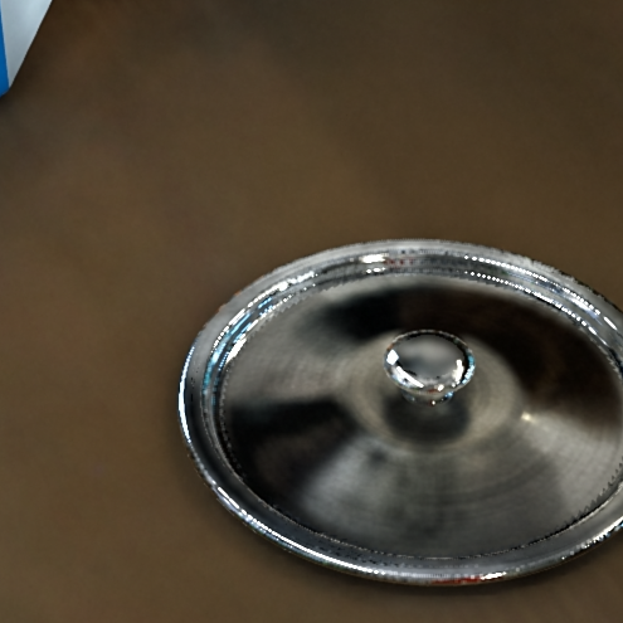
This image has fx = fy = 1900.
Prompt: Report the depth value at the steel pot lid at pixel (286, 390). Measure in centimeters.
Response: 37 centimeters

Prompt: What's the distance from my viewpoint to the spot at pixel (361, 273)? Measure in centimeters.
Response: 40 centimeters

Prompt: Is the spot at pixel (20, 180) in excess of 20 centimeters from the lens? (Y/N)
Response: Y

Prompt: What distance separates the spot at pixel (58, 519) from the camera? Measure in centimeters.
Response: 35 centimeters

